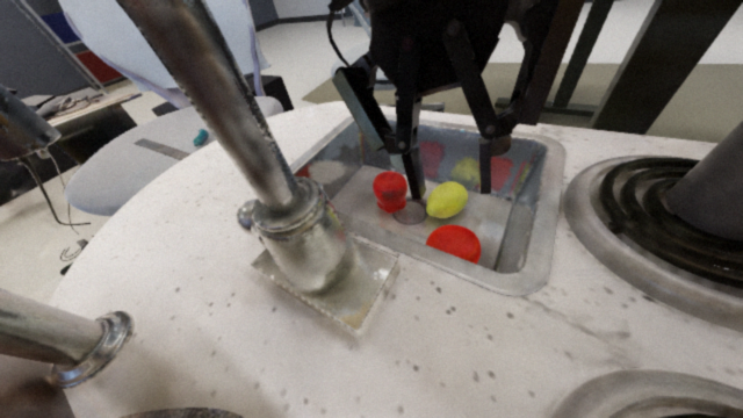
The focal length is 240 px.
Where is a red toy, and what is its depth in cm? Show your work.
Pixel: (394, 192)
Opposite edges: (390, 170), (390, 213)
Apparent span = 213 − 170 = 43 px
Actual span ≈ 4.9 cm
Distance from the camera = focal length × actual span / apparent span = 240 × 4.9 / 43 = 27.3 cm
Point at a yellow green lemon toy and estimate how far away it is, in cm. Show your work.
Pixel: (451, 201)
Opposite edges: (427, 199), (467, 199)
Apparent span = 467 − 427 = 40 px
Actual span ≈ 4.4 cm
Distance from the camera = focal length × actual span / apparent span = 240 × 4.4 / 40 = 26.4 cm
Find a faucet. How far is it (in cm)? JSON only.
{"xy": [185, 52], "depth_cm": 6.3}
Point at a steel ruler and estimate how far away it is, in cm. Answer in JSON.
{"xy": [172, 153], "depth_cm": 53.5}
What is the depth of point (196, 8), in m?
0.061
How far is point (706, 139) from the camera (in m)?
0.965
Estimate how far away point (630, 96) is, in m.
0.333
